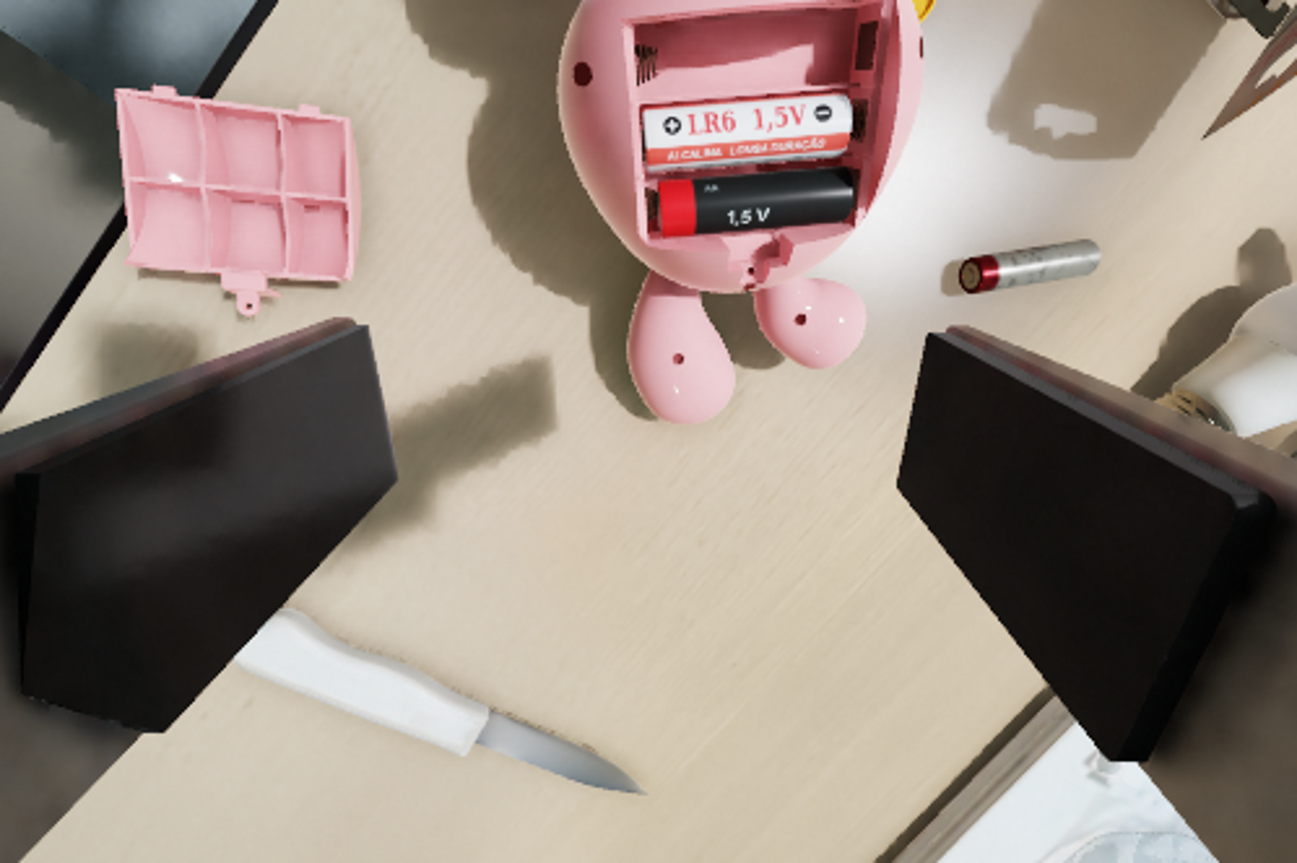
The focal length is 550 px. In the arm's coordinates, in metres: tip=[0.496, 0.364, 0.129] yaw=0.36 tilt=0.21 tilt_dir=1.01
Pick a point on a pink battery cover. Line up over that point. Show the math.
Pink battery cover: at (219, 167)
Where the gripper would land: (605, 331)
Error right in the image ~ -0.115 m
Error up in the image ~ 0.050 m
Image right, in the arm's axes = (cos(yaw), sin(yaw)) = (cos(0.36), sin(0.36)) = (0.936, 0.352)
Image up, in the arm's axes = (-sin(yaw), cos(yaw)) = (-0.352, 0.936)
Move = error right * image right + error up * image up = -0.115 * (0.936, 0.352) + 0.050 * (-0.352, 0.936) = (-0.125, 0.006) m
New position = tip + move = (0.496, 0.364) + (-0.125, 0.006) = (0.371, 0.370) m
Distance to move = sqrt((-0.125)**2 + 0.006**2) = 0.125 m
Lined up to begin with (within 0.02 m)? 0.125 >= 0.02, so no
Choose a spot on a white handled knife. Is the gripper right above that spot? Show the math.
White handled knife: at (308, 671)
Where the gripper would land: (605, 331)
Error right in the image ~ -0.115 m
Error up in the image ~ -0.128 m
Image right, in the arm's axes = (cos(yaw), sin(yaw)) = (cos(0.36), sin(0.36)) = (0.936, 0.352)
Image up, in the arm's axes = (-sin(yaw), cos(yaw)) = (-0.352, 0.936)
Move = error right * image right + error up * image up = -0.115 * (0.936, 0.352) + (-0.128) * (-0.352, 0.936) = (-0.063, -0.160) m
New position = tip + move = (0.496, 0.364) + (-0.063, -0.160) = (0.433, 0.204) m
Distance to move = sqrt((-0.063)**2 + (-0.160)**2) = 0.172 m
Lined up (within 0.02 m)? 0.172 >= 0.02, so no
